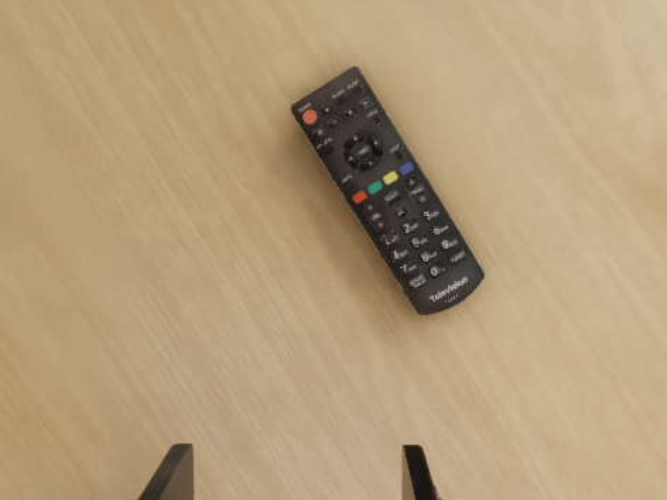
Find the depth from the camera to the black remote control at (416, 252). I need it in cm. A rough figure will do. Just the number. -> 33
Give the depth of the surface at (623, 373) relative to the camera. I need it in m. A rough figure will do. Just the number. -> 0.36
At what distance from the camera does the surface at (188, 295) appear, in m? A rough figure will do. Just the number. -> 0.36
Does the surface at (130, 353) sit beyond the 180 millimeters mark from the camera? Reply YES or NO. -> YES
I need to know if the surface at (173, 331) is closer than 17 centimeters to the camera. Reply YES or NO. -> NO
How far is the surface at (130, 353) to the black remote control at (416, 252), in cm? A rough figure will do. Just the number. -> 20
